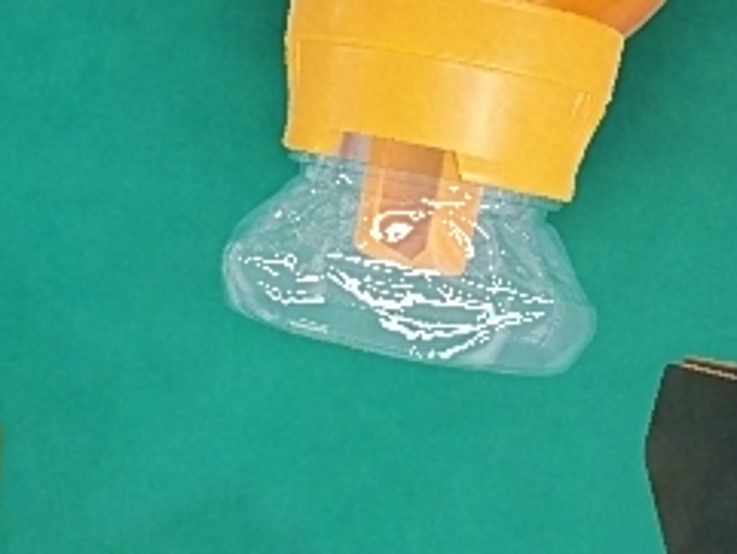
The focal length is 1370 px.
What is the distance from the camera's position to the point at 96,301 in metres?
0.293

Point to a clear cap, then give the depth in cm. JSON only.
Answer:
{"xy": [350, 270], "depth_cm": 20.5}

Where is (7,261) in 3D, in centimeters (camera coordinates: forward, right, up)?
(30.0, -8.0, 0.3)

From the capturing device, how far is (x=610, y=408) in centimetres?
26.0

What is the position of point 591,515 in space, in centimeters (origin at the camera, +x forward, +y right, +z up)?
(26.1, 4.2, -4.5)

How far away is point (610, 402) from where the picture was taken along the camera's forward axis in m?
0.260

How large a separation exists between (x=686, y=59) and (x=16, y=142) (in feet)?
0.469

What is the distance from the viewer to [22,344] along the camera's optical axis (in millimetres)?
299

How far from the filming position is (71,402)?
29.6cm

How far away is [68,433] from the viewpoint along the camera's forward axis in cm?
29.6

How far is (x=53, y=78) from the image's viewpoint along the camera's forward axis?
296 millimetres

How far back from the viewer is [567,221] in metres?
0.262
